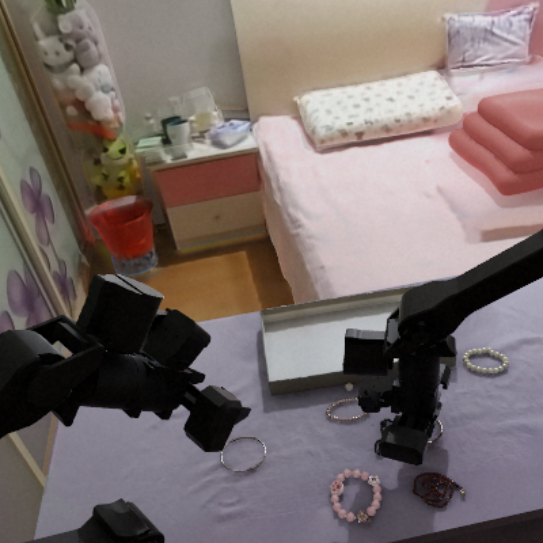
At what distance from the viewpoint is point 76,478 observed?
3.015ft

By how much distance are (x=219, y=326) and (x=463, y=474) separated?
58.2cm

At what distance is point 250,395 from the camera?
1022 mm

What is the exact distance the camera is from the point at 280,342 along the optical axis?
1.130 meters

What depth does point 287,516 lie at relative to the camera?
80.1 cm

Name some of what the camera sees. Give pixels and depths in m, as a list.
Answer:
- pink bead charm bracelet (335, 488): 0.816 m
- pillow (371, 121): 2.625 m

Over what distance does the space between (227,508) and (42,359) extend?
437mm

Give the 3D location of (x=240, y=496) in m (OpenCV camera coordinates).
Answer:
(-0.045, 0.337, 0.843)

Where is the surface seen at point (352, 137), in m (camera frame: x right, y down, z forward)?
(0.362, -0.570, 2.645)

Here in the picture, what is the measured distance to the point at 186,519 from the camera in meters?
0.823

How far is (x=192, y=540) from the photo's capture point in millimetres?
791

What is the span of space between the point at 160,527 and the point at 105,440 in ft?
0.714

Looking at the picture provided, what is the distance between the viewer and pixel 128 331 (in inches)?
22.00

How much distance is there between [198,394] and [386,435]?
0.301 m

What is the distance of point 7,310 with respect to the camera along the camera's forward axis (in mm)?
1923
